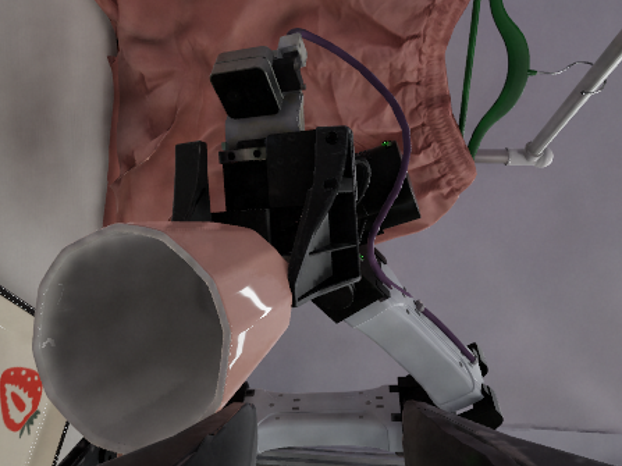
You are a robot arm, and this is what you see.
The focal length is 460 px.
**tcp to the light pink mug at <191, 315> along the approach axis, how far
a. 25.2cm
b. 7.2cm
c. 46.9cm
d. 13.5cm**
d. 13.5cm

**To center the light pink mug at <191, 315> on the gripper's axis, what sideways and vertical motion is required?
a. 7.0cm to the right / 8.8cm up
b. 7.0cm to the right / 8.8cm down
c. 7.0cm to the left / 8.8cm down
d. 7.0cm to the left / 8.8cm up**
c. 7.0cm to the left / 8.8cm down

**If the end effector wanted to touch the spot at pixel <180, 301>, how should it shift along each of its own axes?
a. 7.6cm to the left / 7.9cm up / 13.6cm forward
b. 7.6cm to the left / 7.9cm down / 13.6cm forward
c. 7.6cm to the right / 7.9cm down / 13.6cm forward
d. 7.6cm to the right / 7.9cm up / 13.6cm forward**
b. 7.6cm to the left / 7.9cm down / 13.6cm forward

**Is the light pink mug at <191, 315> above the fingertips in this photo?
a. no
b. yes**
b. yes

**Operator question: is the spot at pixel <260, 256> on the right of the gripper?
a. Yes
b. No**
b. No

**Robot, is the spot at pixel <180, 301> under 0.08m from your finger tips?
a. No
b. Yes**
a. No

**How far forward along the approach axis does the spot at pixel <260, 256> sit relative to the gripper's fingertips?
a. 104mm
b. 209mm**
a. 104mm

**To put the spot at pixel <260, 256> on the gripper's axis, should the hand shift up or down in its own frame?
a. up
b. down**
b. down

